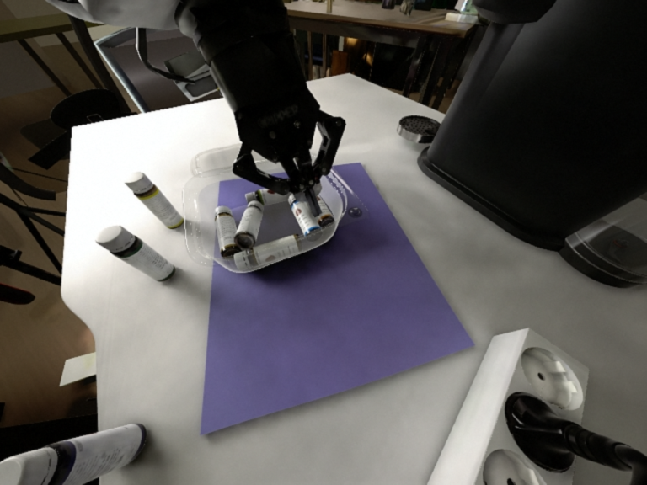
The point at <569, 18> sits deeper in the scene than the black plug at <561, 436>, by 6.9 cm.
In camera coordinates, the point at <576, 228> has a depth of 24.4 cm.
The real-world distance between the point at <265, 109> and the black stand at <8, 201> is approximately 100.1 cm.
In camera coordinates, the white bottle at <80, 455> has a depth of 11.0 cm.
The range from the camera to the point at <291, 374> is 17.6 cm.
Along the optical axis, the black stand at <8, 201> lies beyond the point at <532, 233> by 32.2 cm.
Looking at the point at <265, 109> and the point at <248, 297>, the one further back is the point at <248, 297>.
